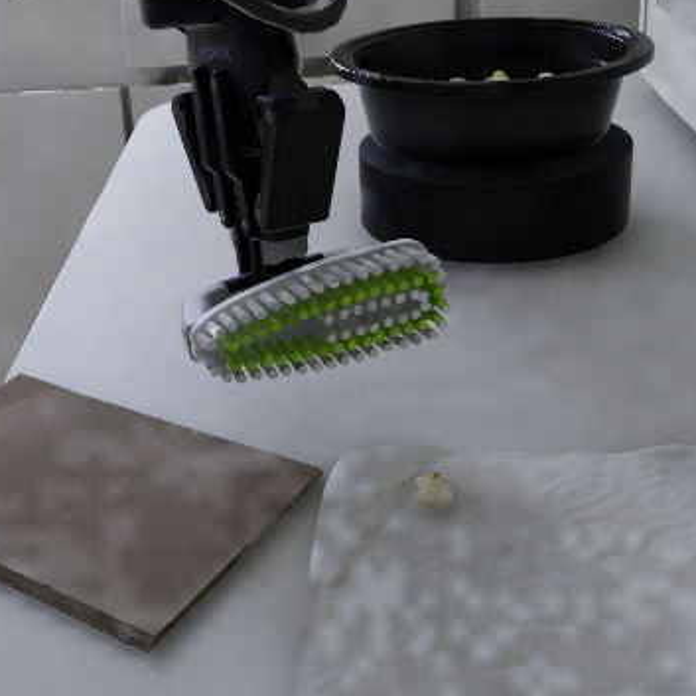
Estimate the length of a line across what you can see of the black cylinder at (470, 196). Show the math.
Real span: about 14.7 cm
Edges: (360, 201), (630, 190)
Span in pixels = sqrt((630 - 360)^2 + (201 - 190)^2) = 270 px
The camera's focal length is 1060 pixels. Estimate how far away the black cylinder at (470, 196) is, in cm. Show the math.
Distance from the camera = focal length * real span / span in pixels = 1060 * 14.7 / 270 = 57.7 cm
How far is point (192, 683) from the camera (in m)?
0.312
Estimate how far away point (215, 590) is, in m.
0.349
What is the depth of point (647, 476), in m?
0.379
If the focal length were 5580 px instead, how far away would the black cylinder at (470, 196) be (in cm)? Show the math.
Distance from the camera = focal length * real span / span in pixels = 5580 * 14.7 / 270 = 303.8 cm
